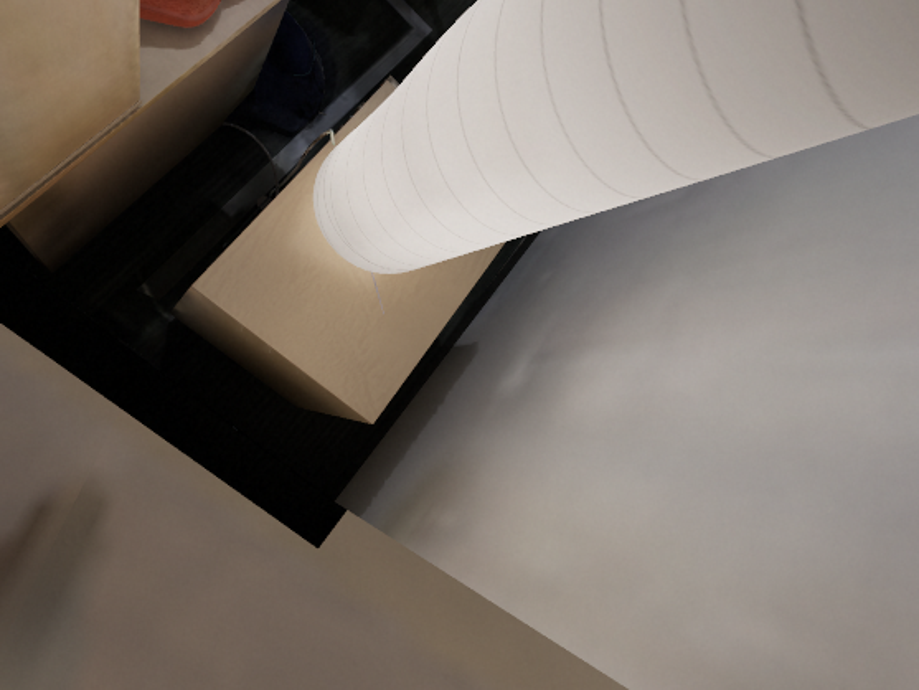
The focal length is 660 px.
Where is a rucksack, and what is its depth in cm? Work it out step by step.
Location: (301, 86)
Endpoints: (265, 128), (313, 39)
Size in the image = √((313 − 265)² + (128 − 39)²) = 101 px
Real size ≈ 28.3 cm
Depth = focal length × real size ÷ size in the image = 660 × 28.3 ÷ 101 = 184.9 cm
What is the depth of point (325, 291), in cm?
122.9
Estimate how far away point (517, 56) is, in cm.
55.0
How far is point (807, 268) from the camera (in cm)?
101.8
